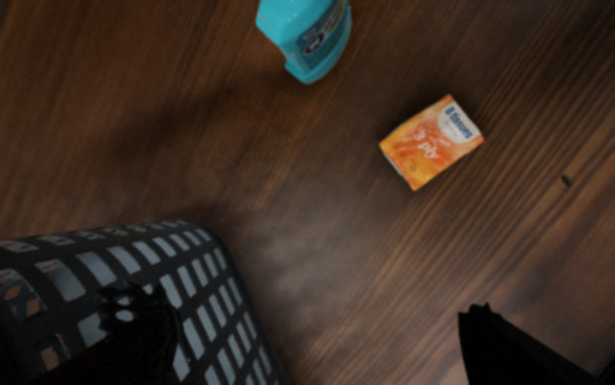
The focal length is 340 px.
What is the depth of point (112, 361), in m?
0.07
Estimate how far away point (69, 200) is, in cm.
40.5
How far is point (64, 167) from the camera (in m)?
0.40
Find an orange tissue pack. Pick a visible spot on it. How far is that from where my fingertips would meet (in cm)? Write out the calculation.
Where the fingertips would meet: at (314, 326), depth ≈ 9.7 cm
Orange tissue pack: at (428, 129), depth ≈ 30.6 cm
Ahead = object depth - fingertip depth = 30.6 - 9.7 = 20.9 cm
Right of the fingertips ≈ 10.7 cm
Down from the fingertips ≈ -9.5 cm
Total distance = sqrt(ahead^2 + right^2 + down^2) = sqrt(20.9^2 + 10.7^2 + (-9.5)^2) = 25.3 cm
